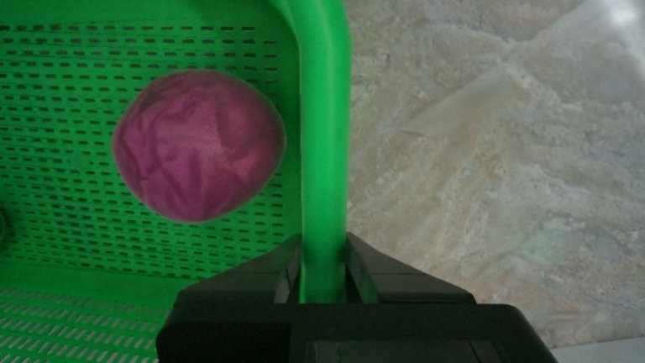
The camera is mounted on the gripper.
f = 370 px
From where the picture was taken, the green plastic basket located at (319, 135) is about 0.111 meters away.
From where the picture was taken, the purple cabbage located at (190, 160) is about 0.151 meters away.
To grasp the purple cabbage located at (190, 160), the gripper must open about 0.069 meters.
